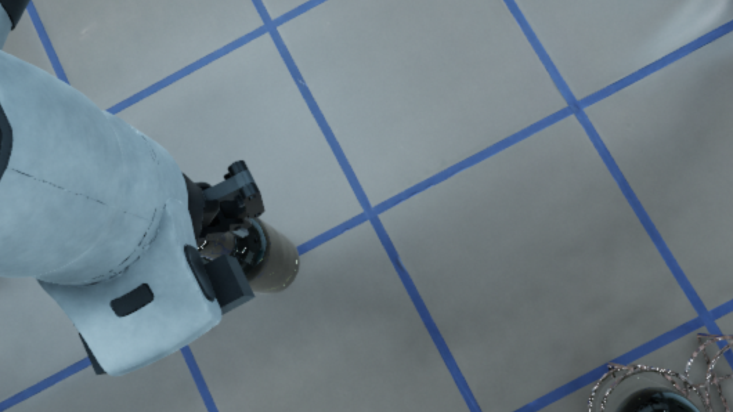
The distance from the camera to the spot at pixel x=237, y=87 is 0.83 meters.
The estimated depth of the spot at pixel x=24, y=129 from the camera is 0.26 meters.
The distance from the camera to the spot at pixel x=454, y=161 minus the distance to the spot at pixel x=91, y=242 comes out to 0.48 meters.
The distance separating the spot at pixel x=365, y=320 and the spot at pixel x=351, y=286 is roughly 0.04 meters.
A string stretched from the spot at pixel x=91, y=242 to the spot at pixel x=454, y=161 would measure 0.53 meters.
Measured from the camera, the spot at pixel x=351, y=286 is 0.79 meters away.
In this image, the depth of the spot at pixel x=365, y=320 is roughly 0.78 meters.
